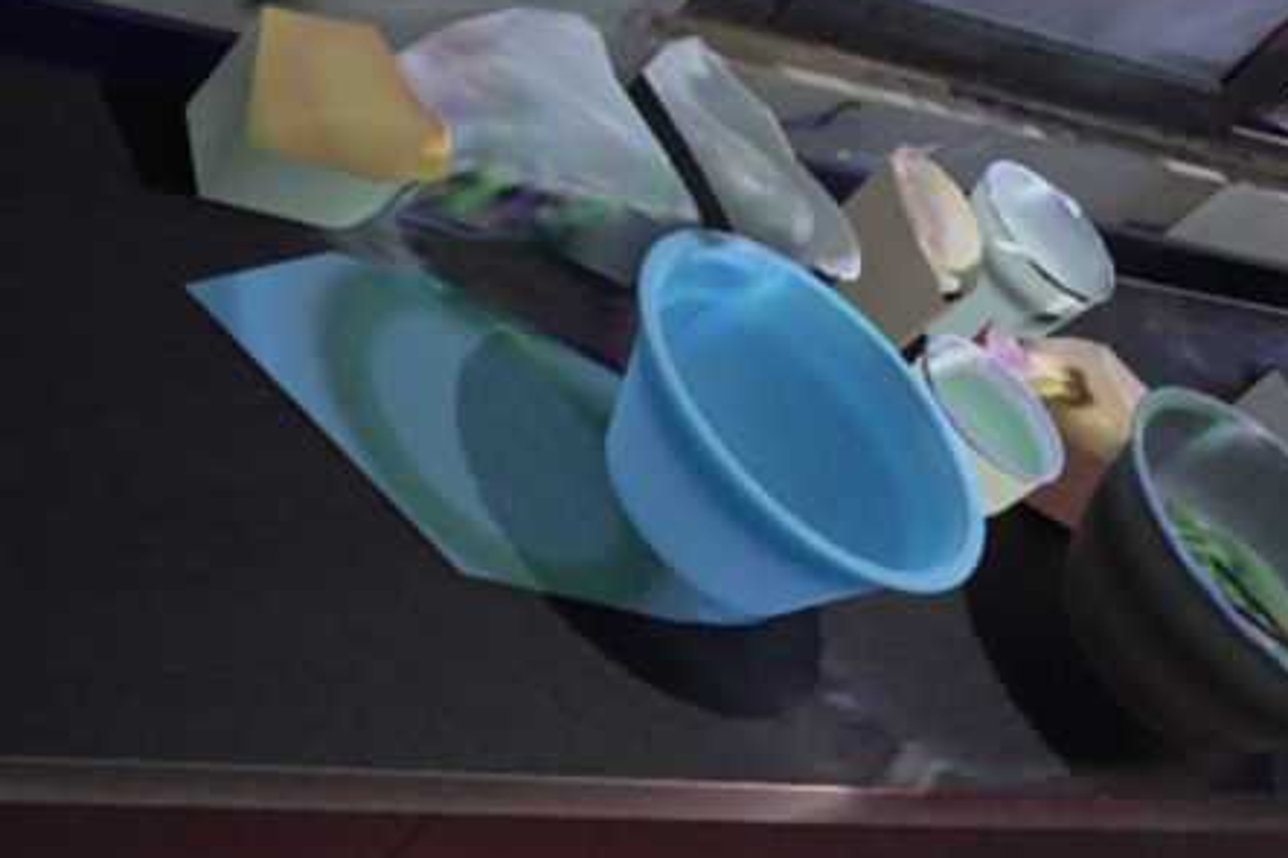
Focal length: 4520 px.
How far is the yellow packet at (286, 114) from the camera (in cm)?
298.4
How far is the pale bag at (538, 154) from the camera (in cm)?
315.6
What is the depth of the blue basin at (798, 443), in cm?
286.8
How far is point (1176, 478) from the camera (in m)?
3.34
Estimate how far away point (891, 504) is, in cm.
302.8
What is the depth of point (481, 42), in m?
2.99
